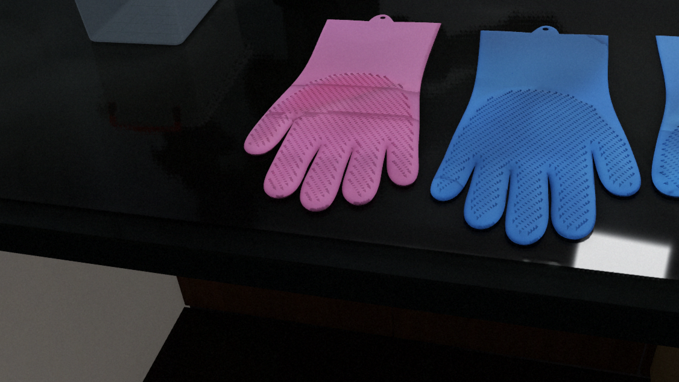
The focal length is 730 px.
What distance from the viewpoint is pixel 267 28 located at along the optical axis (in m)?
0.82

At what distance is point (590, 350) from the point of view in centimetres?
134.9

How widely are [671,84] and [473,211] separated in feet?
0.86

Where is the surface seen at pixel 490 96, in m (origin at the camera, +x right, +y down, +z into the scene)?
(0.138, -0.087, 0.667)

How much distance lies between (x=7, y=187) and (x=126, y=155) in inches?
4.01

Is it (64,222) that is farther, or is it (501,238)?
(64,222)

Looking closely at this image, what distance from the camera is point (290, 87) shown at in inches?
27.72

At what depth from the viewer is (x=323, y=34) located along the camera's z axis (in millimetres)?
791

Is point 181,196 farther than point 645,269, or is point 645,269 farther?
point 181,196

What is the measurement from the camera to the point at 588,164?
1.882 feet

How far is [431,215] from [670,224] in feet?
0.56

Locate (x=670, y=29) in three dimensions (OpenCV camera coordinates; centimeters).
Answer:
(33.9, -16.6, 74.9)

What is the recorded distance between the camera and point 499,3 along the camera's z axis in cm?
82.4

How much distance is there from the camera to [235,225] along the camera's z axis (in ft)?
1.83

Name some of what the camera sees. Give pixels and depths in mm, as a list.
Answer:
- blue rubber glove [553, 126]: 614 mm
- pink rubber glove [368, 106]: 659 mm

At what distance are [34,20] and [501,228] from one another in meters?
0.65

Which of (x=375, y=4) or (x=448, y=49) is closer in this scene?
(x=448, y=49)

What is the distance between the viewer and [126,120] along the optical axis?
0.69m
